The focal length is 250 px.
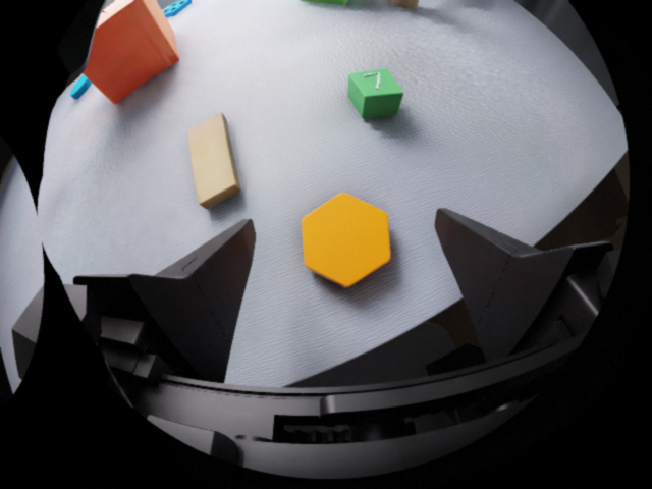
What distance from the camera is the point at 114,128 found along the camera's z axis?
180mm

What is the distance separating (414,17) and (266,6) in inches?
7.10

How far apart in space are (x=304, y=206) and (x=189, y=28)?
1.045 feet

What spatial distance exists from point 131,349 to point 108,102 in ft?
1.100

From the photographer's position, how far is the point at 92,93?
0.204m

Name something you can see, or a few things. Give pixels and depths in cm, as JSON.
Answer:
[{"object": "orange hexagonal block", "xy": [348, 234], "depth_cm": 13.3}, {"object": "small tan rectangular block", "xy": [214, 136], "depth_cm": 15.4}, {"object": "small green cube", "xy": [370, 94], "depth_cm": 14.0}]

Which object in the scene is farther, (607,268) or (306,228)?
(306,228)

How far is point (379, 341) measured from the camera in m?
0.136

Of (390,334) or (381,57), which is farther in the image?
(381,57)

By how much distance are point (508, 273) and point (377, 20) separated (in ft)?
0.920

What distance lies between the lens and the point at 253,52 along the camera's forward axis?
0.609 feet

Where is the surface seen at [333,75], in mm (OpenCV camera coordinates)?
(6, -138, 173)

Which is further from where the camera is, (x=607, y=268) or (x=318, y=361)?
(x=318, y=361)

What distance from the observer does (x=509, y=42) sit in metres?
0.188

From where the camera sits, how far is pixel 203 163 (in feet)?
0.491

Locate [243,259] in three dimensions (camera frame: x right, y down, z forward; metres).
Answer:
(-0.034, 0.006, 0.100)

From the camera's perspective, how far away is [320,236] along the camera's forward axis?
134 mm

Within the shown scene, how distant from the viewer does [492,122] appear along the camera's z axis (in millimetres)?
161
